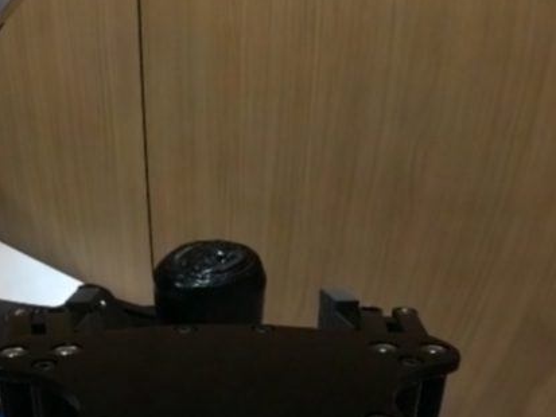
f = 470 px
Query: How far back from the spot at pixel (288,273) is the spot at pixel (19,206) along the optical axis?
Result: That's about 219 mm.
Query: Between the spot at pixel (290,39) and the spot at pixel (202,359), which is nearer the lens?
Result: Should be the spot at pixel (202,359).
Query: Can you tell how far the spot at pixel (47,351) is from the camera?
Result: Close to 73 mm.
